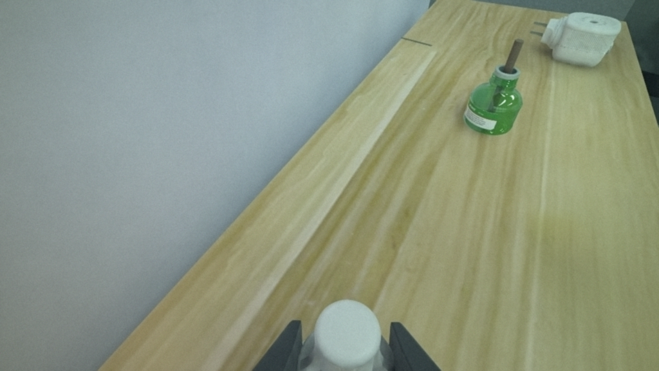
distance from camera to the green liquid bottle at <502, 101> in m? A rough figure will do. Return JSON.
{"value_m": 0.30}
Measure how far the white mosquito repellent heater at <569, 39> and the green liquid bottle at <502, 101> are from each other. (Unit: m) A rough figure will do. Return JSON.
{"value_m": 0.21}
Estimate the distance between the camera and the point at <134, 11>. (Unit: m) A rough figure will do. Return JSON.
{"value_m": 0.15}
